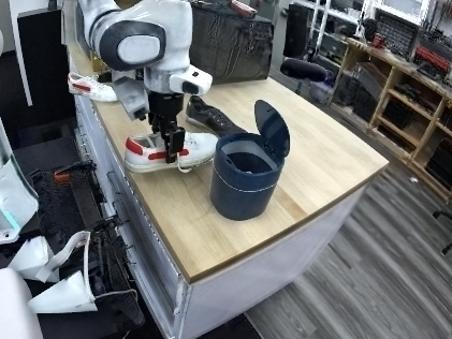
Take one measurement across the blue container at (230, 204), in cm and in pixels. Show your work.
True size: about 13.3 cm
Opposite edges: (209, 186), (267, 206)
Size in the image = sqrt((267 - 209)^2 + (206 - 186)^2) = 61 px
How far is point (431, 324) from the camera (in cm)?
103.4
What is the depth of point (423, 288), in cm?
124.2
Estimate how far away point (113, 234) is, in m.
0.568
